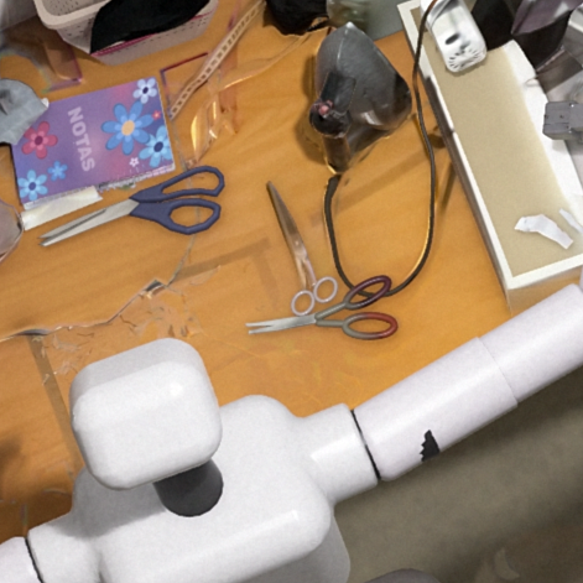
- which one closer to camera, the surface at (102,449) or the blue handled scissors seen at (140,202)?
- The nearer one is the surface at (102,449).
- How far into the scene is the black cloth seen at (133,14), counting from the camera (m)?
- Its depth is about 4.22 metres.
- Depth reading at the surface at (82,552) (m)?
- About 3.66 metres from the camera.
- In this picture, how far from the camera is the purple notebook seen at (88,146) (m)?
- Its depth is about 4.39 metres.
- From where this photo was taken, how far away is the dark grey iron seen at (370,113) (m)?
- Looks like 4.25 metres.
- The surface at (474,140) — depth (m)?
- The camera is 4.33 metres from the surface at (474,140).
